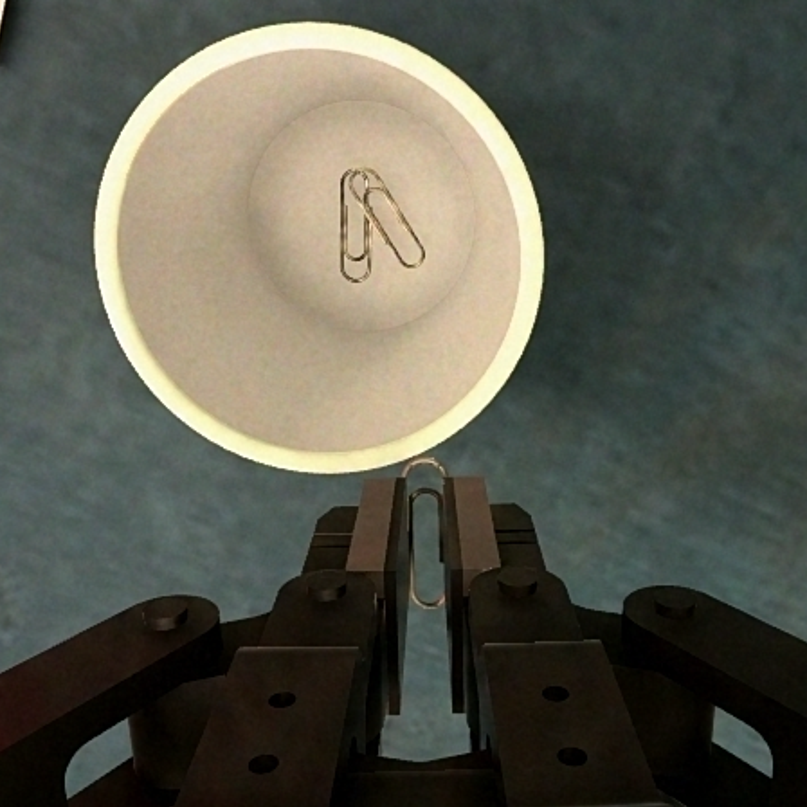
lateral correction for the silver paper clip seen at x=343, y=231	Left
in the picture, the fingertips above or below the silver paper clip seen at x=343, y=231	Below
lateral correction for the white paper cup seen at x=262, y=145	Left
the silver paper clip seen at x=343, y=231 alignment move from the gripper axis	Left by 20 millimeters / up by 39 millimeters
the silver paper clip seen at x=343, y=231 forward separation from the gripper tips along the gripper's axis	102 millimeters
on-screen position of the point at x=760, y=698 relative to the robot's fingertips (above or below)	Below
